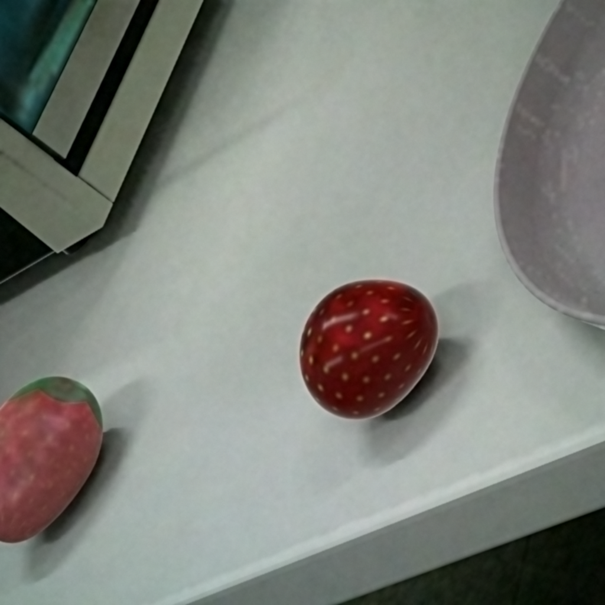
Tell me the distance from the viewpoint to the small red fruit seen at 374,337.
65.9 cm.
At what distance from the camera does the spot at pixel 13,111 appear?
92.9 cm.
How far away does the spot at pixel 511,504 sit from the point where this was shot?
62.3 cm.
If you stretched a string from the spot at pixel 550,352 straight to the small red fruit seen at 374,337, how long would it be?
5.4 cm.
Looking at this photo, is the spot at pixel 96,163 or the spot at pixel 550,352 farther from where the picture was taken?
The spot at pixel 96,163.
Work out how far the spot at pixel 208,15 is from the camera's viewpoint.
105.9 cm.
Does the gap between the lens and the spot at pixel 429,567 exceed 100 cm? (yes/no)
No.
